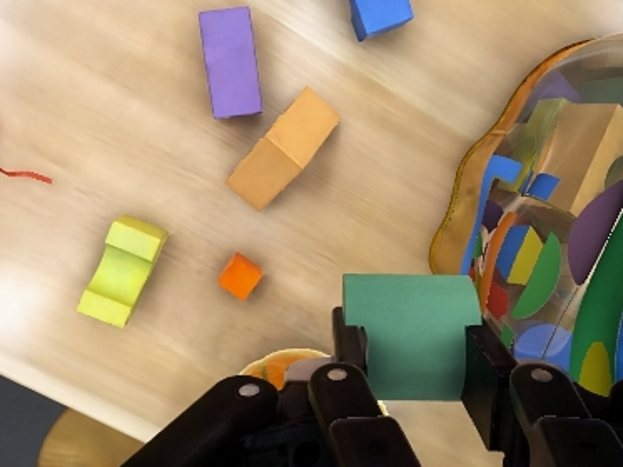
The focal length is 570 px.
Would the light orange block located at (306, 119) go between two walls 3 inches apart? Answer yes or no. yes
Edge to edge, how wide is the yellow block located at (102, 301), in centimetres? 3.9 centimetres
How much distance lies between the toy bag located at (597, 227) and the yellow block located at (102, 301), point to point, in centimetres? 33.6 centimetres
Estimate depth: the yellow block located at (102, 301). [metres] 0.428 metres
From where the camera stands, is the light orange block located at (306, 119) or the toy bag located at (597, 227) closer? the toy bag
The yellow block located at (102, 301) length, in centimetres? 8.2 centimetres
